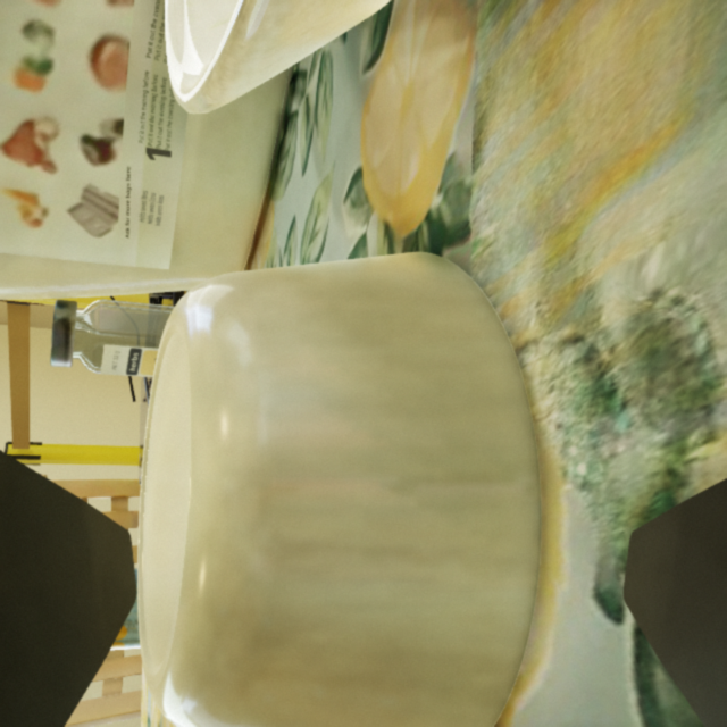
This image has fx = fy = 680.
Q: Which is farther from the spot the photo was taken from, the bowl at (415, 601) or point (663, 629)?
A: the bowl at (415, 601)
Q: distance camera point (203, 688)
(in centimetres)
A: about 13.7cm
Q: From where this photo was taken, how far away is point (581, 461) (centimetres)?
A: about 12.9cm
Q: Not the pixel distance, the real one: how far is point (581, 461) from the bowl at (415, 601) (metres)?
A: about 0.042m
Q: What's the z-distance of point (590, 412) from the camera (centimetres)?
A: about 12.8cm
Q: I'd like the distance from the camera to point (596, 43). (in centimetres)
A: about 13.5cm
